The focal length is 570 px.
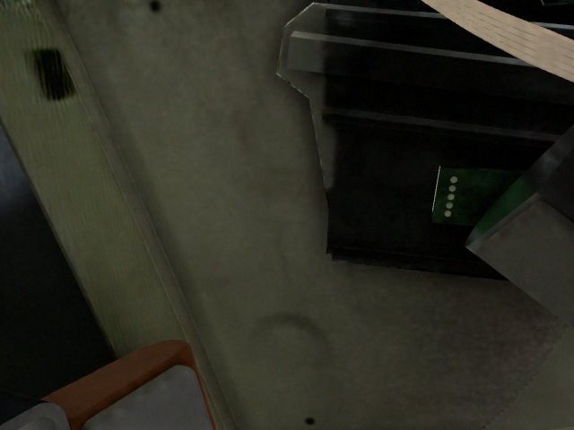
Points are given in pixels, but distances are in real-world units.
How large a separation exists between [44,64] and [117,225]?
4.2 centimetres

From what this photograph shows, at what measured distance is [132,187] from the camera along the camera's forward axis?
0.16 metres

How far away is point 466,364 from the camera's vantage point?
162 millimetres

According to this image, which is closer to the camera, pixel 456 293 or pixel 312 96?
pixel 312 96

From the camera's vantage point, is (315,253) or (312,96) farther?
(315,253)

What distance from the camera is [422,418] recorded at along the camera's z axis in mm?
170

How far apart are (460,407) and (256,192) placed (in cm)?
8.7

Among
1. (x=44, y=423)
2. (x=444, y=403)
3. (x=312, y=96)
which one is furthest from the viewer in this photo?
(x=444, y=403)

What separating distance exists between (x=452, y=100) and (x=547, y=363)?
86 mm

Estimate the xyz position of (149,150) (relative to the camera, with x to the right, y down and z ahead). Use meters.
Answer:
(-0.037, -0.017, 0.153)

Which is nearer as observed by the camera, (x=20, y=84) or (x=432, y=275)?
(x=20, y=84)

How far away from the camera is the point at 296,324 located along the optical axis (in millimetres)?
165

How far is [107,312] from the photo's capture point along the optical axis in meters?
0.13

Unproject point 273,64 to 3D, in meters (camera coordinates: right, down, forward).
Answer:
(-0.003, -0.037, 0.140)

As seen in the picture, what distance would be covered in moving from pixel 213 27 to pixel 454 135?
0.06m

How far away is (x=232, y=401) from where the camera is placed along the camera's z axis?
17.8 centimetres

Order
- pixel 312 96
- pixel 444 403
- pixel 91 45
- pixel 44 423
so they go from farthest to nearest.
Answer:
pixel 444 403
pixel 91 45
pixel 312 96
pixel 44 423

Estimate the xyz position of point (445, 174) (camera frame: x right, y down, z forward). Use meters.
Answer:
(0.033, -0.008, 0.119)

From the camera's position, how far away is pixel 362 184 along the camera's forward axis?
0.414ft

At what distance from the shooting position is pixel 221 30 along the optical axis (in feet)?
0.46

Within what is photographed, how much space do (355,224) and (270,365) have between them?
6.3cm

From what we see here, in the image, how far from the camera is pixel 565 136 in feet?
0.33

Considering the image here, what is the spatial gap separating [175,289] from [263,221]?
34 mm
